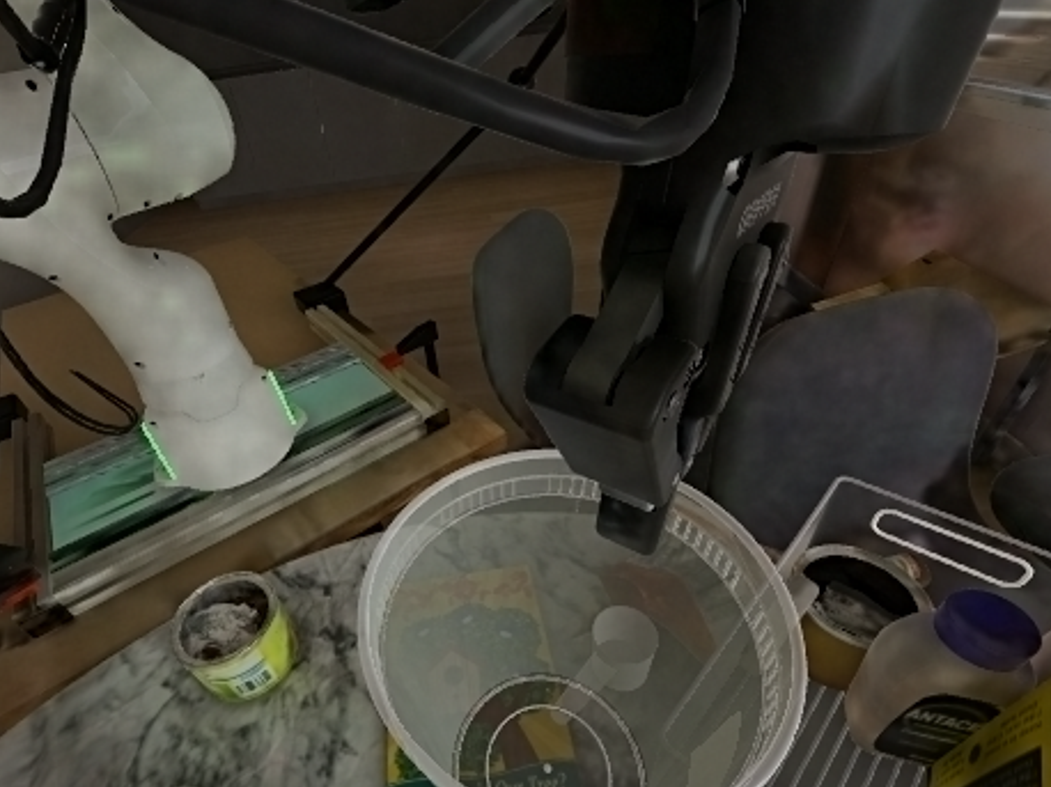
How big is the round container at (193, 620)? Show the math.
Physical size ≈ 10.3 cm
Edges: (194, 592), (280, 678)
Size in the image = √((280 − 194)² + (678 − 592)²) = 122 px
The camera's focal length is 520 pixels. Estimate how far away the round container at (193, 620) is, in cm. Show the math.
Distance = focal length × physical size / size in the image = 520 × 10.3 / 122 = 43.9 cm
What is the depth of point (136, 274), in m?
0.451
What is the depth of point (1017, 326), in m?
1.286
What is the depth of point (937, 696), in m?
0.288
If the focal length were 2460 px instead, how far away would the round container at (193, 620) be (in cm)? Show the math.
Distance = focal length × physical size / size in the image = 2460 × 10.3 / 122 = 207.7 cm
